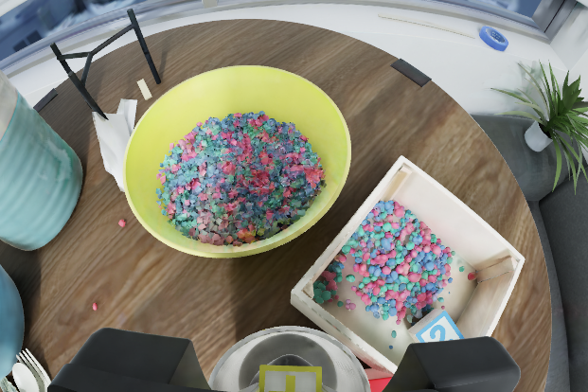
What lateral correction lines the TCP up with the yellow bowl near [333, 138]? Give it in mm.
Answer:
right: 34
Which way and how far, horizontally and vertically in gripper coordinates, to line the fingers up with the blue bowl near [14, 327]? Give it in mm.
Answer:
left: 259, down: 27
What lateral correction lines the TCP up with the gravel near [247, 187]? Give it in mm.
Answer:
left: 35
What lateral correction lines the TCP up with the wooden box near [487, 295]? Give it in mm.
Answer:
right: 160
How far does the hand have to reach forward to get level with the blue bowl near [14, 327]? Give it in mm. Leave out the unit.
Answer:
46
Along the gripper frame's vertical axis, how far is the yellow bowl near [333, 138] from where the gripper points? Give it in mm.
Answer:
up: 113
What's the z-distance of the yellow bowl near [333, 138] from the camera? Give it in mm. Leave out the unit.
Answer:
233
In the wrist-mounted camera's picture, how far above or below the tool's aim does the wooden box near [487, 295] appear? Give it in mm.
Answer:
up: 5
